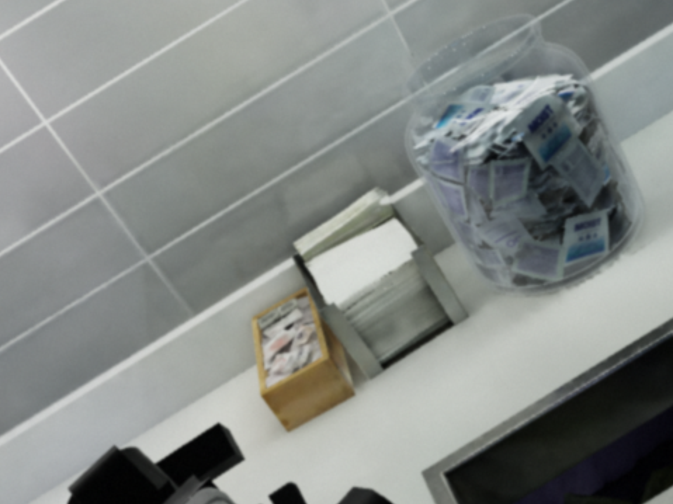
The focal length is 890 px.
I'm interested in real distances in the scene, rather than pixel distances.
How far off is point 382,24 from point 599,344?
0.45 m

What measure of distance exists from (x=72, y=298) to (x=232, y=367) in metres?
0.22

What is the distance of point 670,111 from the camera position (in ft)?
3.79

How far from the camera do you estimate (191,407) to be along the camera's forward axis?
1.18 meters

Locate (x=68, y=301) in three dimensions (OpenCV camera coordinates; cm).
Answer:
(-33.3, 6.1, 111.5)

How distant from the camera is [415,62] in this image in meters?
1.08

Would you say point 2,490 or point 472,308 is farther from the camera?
point 2,490

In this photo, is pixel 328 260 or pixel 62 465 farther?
pixel 62 465

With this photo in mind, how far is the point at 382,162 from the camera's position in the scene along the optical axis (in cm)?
112.3

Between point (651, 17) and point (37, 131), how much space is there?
0.77m

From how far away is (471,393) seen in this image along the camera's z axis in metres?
0.91

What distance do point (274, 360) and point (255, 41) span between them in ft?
1.22

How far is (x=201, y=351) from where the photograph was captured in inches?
45.68

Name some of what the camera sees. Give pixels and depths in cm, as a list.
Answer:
- metal napkin holder [340, 323]: 98.5 cm

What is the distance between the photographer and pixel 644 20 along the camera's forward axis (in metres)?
1.12

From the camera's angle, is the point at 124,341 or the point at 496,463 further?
the point at 124,341

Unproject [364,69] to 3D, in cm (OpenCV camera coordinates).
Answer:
(3.4, -22.1, 107.0)

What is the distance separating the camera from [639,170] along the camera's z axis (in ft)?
3.55
